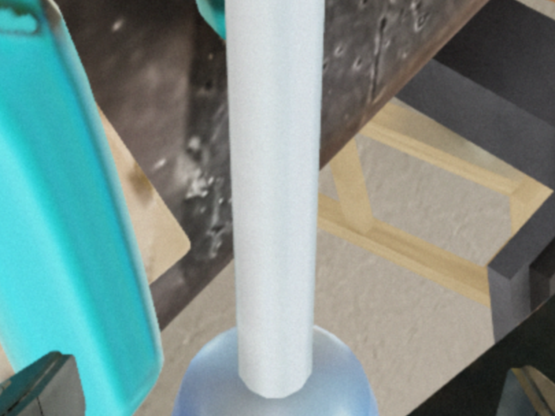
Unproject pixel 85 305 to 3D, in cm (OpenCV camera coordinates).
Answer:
(-3.2, 1.7, 21.4)

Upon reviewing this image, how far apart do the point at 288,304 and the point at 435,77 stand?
51.3 centimetres

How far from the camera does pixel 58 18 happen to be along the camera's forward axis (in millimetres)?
184

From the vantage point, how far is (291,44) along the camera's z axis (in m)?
0.092

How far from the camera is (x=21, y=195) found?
7.50 inches

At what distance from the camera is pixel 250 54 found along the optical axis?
94mm

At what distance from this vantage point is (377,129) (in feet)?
5.608

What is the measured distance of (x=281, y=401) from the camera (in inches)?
5.09

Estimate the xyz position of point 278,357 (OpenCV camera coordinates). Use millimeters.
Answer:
(0, 15, 123)

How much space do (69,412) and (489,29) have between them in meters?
0.496

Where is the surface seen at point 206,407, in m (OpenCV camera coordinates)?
(-0.007, 0.021, 0.130)

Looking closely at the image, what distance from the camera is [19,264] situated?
19.8 cm

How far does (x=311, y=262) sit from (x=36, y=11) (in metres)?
0.080

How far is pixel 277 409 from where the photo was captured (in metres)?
0.129

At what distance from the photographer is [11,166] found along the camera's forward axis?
0.612ft

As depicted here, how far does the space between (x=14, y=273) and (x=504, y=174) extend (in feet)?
4.776
